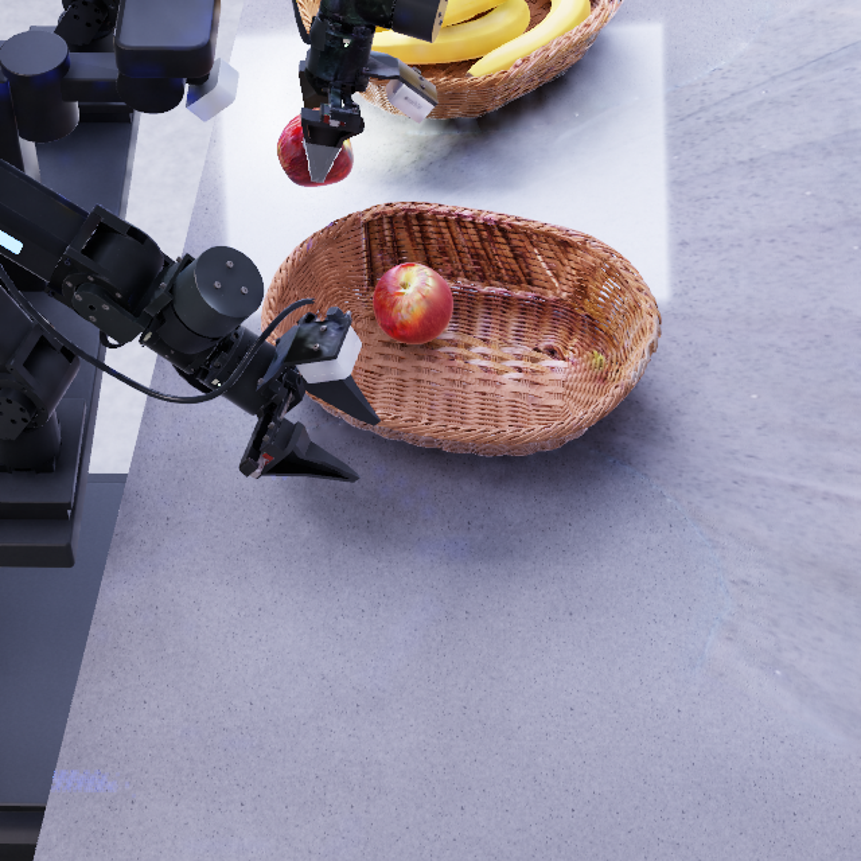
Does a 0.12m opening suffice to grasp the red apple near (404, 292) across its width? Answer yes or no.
yes
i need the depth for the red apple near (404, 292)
2.34m
